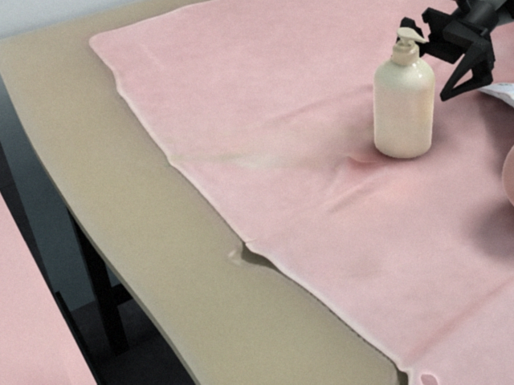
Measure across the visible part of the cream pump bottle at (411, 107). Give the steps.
Real size ~ 7.6 cm
Edge pixels: (373, 107), (433, 107)
Apparent size = 433 - 373 = 60 px
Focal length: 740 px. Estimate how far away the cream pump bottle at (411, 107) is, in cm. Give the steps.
Distance from the camera = focal length * real size / apparent size = 740 * 7.6 / 60 = 93.7 cm
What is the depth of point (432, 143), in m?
1.005
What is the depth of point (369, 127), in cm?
104.8
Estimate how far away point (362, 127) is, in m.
1.050
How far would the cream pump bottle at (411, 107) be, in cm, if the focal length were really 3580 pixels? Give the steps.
Distance from the camera = focal length * real size / apparent size = 3580 * 7.6 / 60 = 453.5 cm
